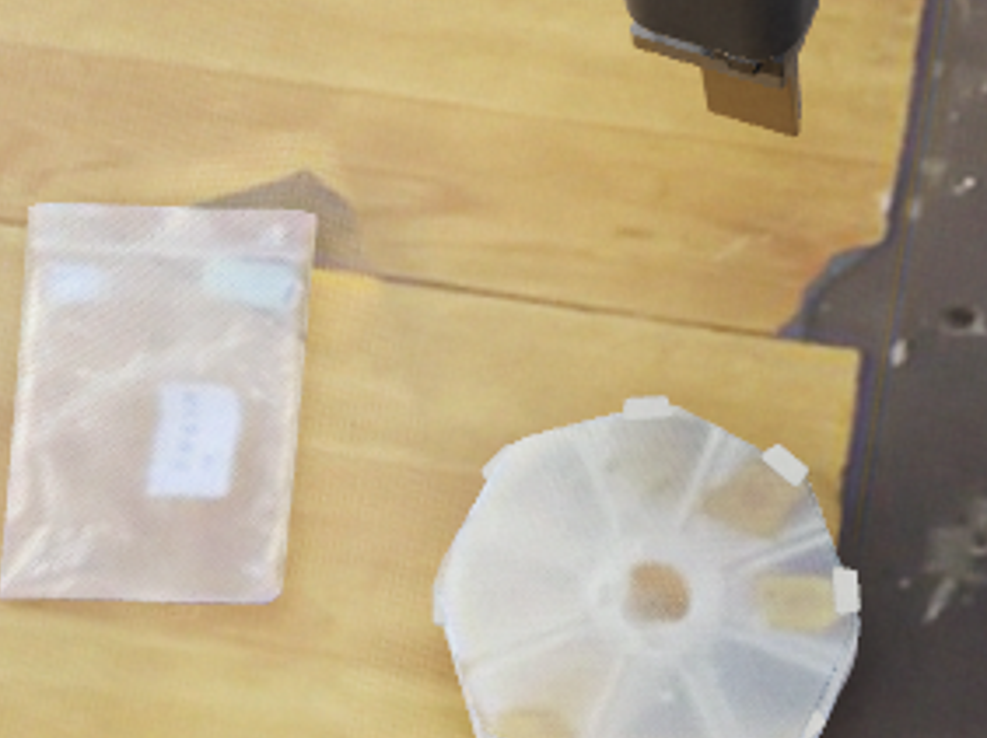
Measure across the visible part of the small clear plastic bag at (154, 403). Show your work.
Physical size ≈ 7.3 cm
Edges: (17, 393), (300, 415)
Size in pixels = √((300 − 17)² + (415 − 393)²) = 284 px
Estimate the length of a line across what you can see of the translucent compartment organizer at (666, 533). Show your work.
Physical size ≈ 10.0 cm
Edges: (434, 591), (857, 591)
Size in pixels = 857 − 434 = 423 px
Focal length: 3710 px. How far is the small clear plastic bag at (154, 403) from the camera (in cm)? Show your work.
Depth = focal length × physical size ÷ size in pixels = 3710 × 7.3 ÷ 284 = 95.4 cm
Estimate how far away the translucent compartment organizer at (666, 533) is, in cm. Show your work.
Depth = focal length × physical size ÷ size in pixels = 3710 × 10.0 ÷ 423 = 87.7 cm
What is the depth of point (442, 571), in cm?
88.3
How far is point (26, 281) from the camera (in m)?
0.96
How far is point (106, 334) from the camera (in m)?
0.95
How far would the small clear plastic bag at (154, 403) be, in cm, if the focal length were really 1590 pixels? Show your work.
Depth = focal length × physical size ÷ size in pixels = 1590 × 7.3 ÷ 284 = 40.9 cm
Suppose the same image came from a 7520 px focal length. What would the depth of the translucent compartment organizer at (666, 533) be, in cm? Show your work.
Depth = focal length × physical size ÷ size in pixels = 7520 × 10.0 ÷ 423 = 177.8 cm
